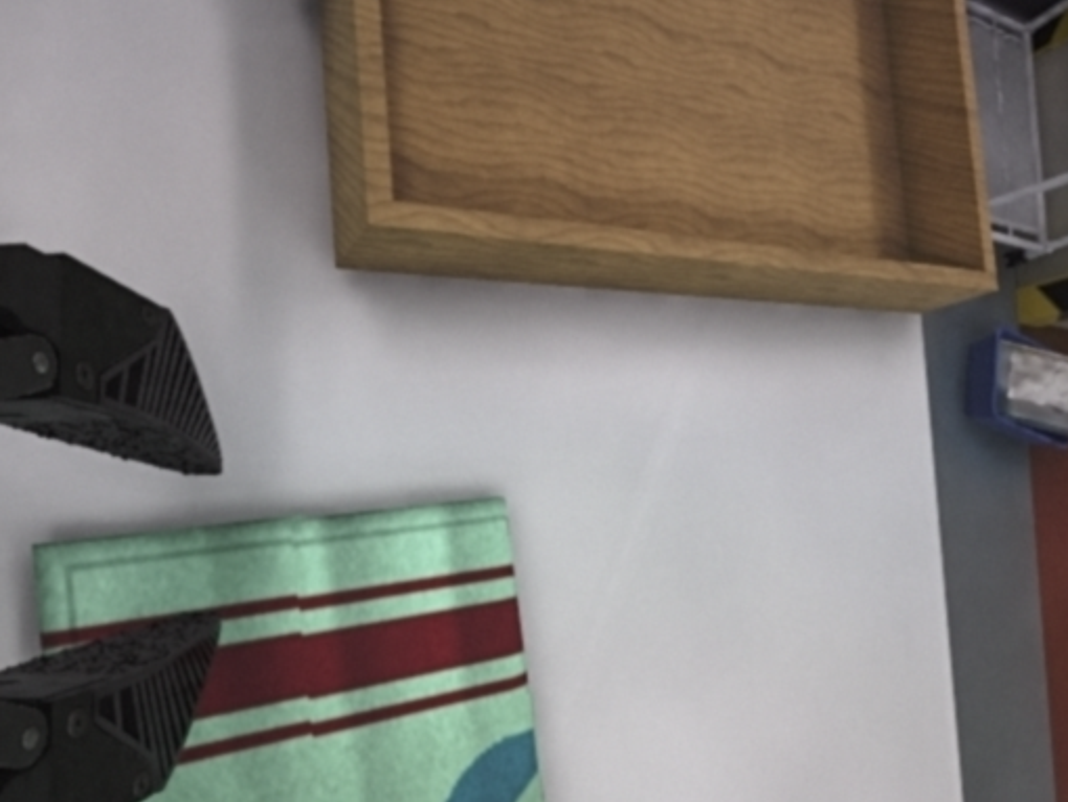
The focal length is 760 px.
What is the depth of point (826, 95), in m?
0.361
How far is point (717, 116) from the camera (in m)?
0.329
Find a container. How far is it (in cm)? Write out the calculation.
Position in the image: (1043, 413)
Opposite edges: (1013, 437), (1049, 350)
Size in pixels = √((1049 - 1013)² + (437 - 350)²) = 94 px
True size ≈ 20.4 cm
Depth = focal length × true size / size in pixels = 760 × 20.4 / 94 = 164.9 cm
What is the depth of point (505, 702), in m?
0.258
